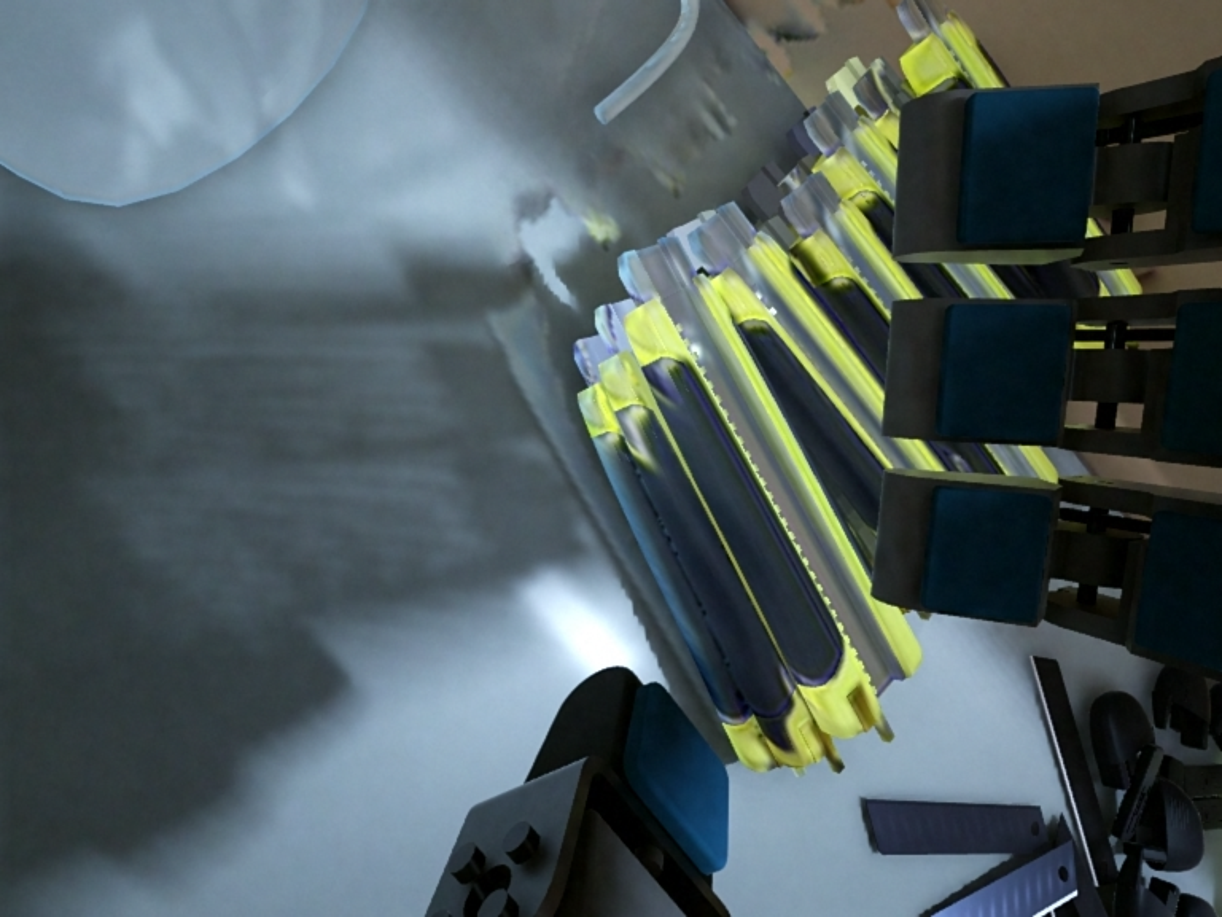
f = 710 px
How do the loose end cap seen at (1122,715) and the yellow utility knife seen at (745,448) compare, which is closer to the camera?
the yellow utility knife
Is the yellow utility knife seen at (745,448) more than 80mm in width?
no
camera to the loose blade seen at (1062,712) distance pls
294mm
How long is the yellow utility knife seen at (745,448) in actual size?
142mm
